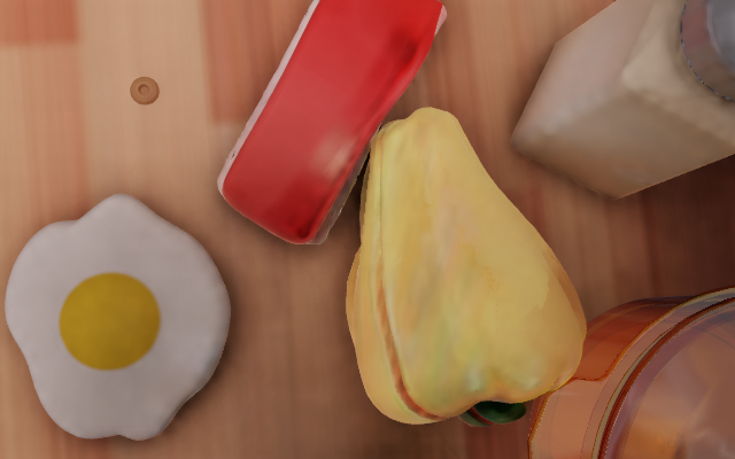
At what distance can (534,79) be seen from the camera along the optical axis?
0.191m

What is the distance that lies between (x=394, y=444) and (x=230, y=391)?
0.045m

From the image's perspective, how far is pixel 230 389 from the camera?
0.176 meters

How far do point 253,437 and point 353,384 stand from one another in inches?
1.13

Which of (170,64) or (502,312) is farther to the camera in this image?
(170,64)

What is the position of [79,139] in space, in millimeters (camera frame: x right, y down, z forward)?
(-74, -23, 176)

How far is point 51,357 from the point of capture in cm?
16.5

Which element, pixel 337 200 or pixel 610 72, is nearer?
pixel 610 72

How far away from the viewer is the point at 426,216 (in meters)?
0.150

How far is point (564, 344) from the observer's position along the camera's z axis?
13.5 cm

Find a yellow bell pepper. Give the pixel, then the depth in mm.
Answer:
(433, 211), 149 mm

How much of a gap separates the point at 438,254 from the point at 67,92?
10.6cm

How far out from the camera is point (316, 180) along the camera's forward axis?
0.536 ft

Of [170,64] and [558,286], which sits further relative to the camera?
[170,64]

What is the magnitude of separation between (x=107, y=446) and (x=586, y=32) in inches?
6.16

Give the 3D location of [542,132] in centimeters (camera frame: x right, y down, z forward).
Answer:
(4.3, -2.4, 16.8)

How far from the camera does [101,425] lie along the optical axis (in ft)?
0.541

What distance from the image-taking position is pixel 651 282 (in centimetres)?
19.0
